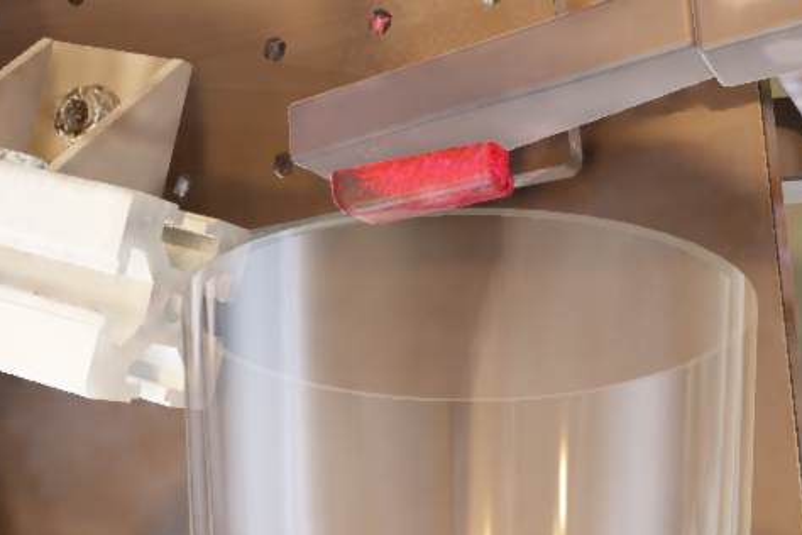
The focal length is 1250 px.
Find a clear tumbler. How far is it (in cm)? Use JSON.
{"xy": [384, 403], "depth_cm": 13.1}
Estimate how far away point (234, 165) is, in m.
0.270
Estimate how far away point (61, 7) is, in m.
0.290
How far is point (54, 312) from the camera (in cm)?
23.5
